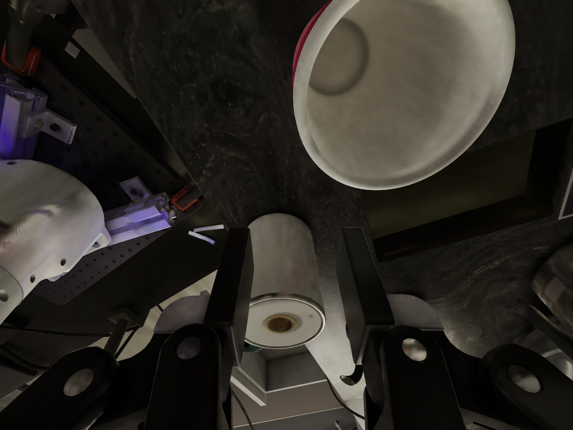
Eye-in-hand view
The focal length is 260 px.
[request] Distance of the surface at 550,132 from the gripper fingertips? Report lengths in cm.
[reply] 40.9
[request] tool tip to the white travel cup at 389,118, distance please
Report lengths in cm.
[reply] 12.8
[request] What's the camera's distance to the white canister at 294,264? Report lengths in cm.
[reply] 26.8
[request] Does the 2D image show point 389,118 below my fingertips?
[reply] no
